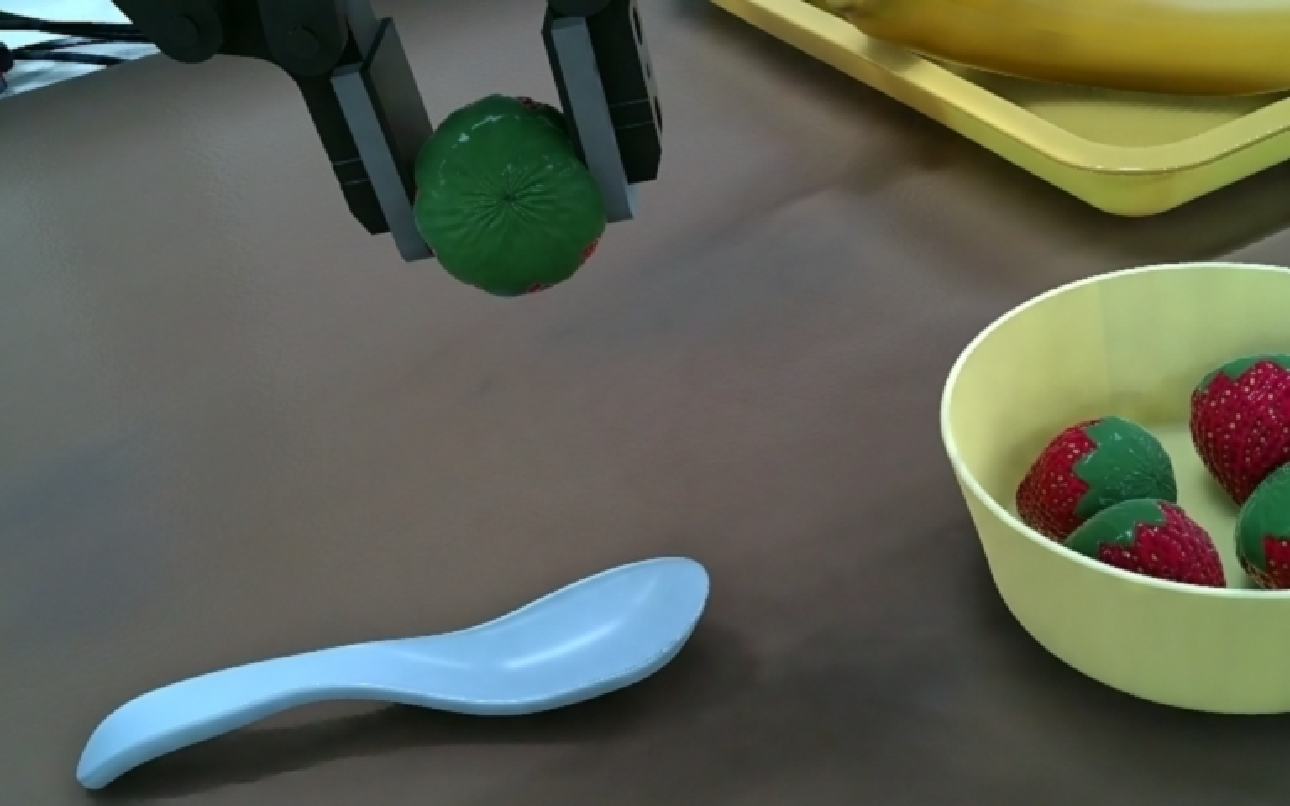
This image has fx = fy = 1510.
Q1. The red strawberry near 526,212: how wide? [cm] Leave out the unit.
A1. 2.9

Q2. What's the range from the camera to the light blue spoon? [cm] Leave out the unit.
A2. 35.4

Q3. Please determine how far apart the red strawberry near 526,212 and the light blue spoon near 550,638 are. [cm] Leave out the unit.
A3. 13.7

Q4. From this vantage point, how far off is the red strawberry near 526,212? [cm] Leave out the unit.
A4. 24.8

